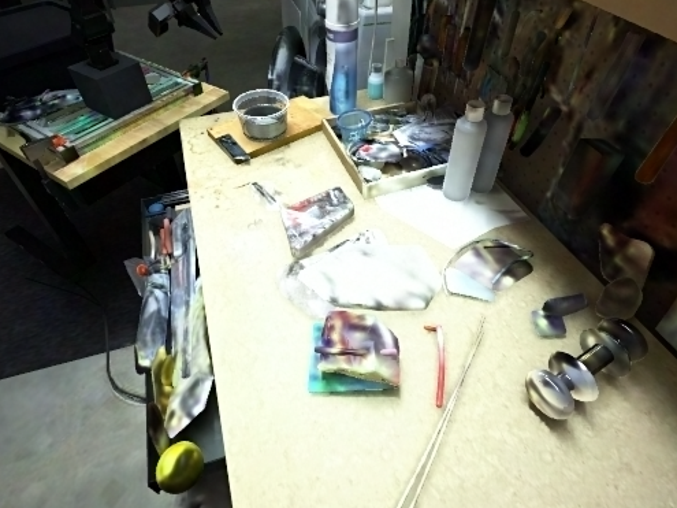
Any idea how far the white plastic bag at (372, 289) is from the clear round plastic container at (250, 125) in millimetres? Format: JSON Answer: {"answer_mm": 468}
Is the white plastic bag at (372, 289) nearer than 300 mm to the camera or not? Format: JSON Answer: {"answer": false}
What's the depth to the clear round plastic container at (250, 125) in millimetres? Format: JSON Answer: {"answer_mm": 828}
please estimate depth for pixel (216, 169)
[millimetres] Format: JSON Answer: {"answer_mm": 836}
In this picture, how far from the camera is pixel (661, 490) in millimetres? Format: JSON Answer: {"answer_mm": 435}
Can you see whether pixel (276, 470) or pixel (293, 211) is farther from the camera? Format: JSON Answer: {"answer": "pixel (293, 211)"}
Do you think pixel (509, 426) or pixel (10, 306) is closer to the camera? Format: JSON Answer: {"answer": "pixel (509, 426)"}
